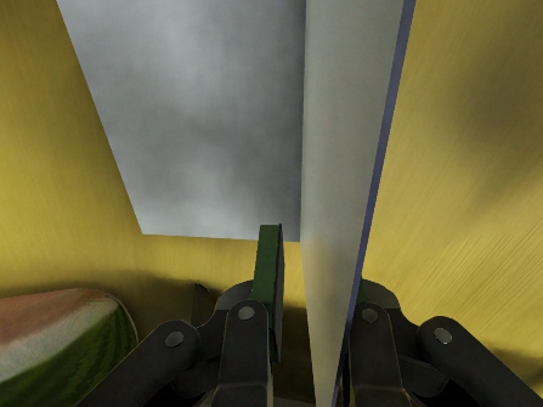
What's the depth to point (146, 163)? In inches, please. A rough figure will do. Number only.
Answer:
9
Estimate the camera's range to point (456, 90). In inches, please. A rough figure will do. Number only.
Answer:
8
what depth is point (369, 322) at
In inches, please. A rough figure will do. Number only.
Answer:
3
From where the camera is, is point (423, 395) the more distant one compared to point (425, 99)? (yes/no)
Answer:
no
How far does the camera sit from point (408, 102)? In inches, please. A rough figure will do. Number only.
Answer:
8
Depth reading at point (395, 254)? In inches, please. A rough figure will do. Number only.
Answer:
12
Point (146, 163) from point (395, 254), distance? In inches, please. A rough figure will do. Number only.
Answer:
10
